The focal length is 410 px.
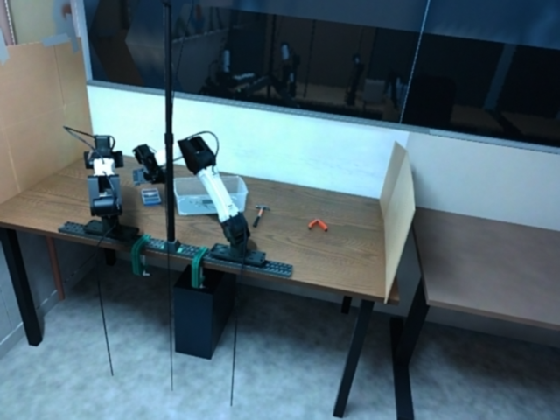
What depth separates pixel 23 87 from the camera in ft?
5.661

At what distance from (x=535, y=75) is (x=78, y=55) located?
2.140 m

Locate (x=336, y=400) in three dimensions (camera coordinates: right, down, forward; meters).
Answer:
(0.247, 0.833, 1.784)

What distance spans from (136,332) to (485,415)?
5.745 feet

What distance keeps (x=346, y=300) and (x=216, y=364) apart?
0.823 metres

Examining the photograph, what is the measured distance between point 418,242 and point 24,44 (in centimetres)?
186.6

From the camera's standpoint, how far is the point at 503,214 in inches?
80.58

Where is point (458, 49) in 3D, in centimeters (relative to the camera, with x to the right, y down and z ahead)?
(78.0, -70.0, 177.8)

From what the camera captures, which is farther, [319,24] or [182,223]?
[319,24]

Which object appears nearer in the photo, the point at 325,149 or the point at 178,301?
the point at 178,301

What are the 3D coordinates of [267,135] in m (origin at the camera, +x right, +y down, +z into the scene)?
(-0.065, -0.382, 2.081)

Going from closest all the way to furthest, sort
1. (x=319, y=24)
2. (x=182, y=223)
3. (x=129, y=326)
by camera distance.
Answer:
(x=182, y=223), (x=319, y=24), (x=129, y=326)

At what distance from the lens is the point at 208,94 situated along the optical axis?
6.809ft

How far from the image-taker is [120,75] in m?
2.117

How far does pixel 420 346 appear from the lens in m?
2.251

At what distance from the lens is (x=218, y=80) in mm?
2035

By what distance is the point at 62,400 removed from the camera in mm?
1760

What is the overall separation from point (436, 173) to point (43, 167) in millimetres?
1890

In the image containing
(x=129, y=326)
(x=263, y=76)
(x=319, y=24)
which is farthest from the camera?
(x=129, y=326)

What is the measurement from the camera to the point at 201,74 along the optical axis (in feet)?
6.682

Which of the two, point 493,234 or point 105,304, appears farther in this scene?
point 105,304

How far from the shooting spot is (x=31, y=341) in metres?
1.974

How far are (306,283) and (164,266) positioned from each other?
1.432 m
